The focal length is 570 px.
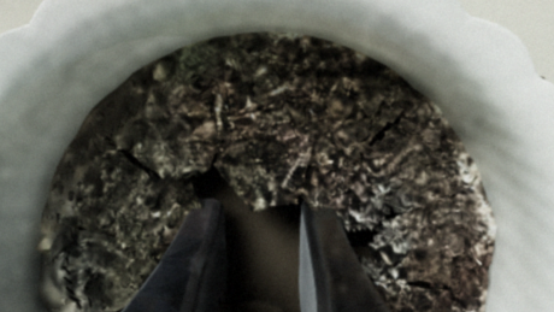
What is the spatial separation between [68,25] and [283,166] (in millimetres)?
53

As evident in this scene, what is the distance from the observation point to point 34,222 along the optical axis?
12.3cm

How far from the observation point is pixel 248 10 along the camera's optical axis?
9.7 centimetres

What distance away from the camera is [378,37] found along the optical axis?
9.9 cm

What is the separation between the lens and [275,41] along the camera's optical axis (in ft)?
0.390

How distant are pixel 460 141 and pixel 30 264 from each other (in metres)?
0.096

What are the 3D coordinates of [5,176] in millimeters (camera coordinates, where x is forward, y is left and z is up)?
(106, 50, -4)

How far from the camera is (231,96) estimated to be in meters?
0.117

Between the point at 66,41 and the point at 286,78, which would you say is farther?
the point at 286,78

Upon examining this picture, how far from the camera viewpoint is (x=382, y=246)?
12.4 centimetres

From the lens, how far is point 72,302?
0.419ft

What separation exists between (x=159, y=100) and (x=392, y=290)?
0.065m

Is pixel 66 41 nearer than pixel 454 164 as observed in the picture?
Yes

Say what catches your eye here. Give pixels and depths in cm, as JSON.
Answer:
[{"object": "dark brown soil", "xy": [178, 68], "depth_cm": 12.0}]

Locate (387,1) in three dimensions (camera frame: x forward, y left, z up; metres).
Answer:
(0.086, -0.017, 0.023)

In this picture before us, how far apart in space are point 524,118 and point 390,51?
0.090 ft

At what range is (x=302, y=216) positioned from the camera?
0.405 feet
